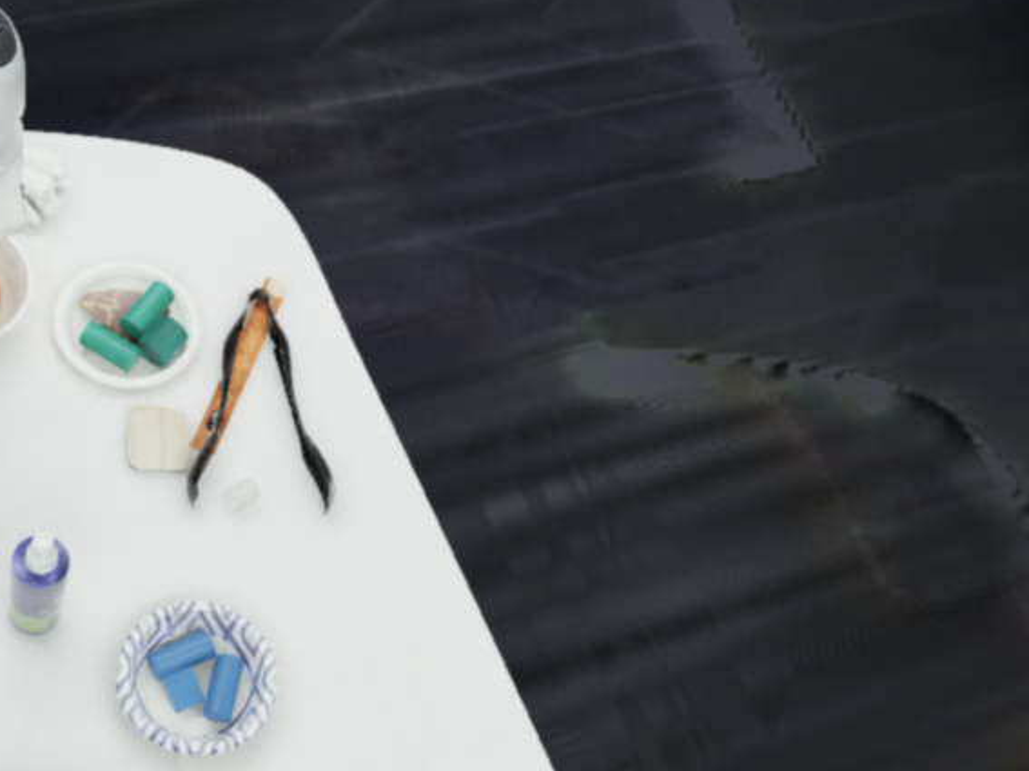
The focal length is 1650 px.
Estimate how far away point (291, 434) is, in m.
1.731
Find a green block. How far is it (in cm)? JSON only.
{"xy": [156, 347], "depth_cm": 169.4}
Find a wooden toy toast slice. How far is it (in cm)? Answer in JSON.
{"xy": [146, 441], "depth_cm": 168.1}
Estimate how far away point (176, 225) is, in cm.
181.2
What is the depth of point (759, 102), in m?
3.110
